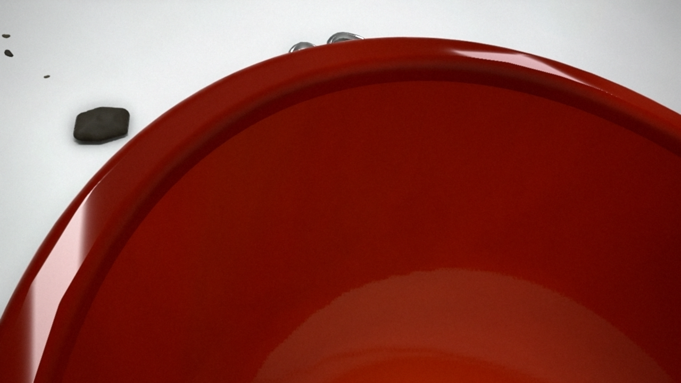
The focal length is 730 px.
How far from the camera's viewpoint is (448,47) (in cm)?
13.9

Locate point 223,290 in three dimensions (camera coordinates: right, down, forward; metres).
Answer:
(-0.021, 0.018, 0.131)

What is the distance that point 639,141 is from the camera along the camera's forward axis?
150 mm

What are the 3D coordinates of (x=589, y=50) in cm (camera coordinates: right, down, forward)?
(9.3, -5.2, 27.1)

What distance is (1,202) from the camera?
16.0 centimetres

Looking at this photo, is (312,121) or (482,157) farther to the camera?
(482,157)

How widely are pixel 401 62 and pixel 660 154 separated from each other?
0.196 ft

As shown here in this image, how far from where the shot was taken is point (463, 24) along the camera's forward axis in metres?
0.256

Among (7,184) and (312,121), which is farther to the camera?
(7,184)

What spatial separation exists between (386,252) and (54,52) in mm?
103

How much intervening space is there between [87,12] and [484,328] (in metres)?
0.136

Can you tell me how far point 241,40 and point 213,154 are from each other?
0.111 metres

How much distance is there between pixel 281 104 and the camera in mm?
120

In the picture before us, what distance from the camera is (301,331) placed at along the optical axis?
0.495 ft

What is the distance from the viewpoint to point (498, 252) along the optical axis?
6.55 inches

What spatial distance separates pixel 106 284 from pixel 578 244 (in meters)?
0.109

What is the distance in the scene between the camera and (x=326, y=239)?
149 millimetres

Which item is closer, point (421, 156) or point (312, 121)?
point (312, 121)

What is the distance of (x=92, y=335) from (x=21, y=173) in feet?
0.285

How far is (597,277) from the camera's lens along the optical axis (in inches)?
6.50

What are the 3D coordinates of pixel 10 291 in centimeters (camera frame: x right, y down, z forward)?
(-6.7, 2.0, 14.8)
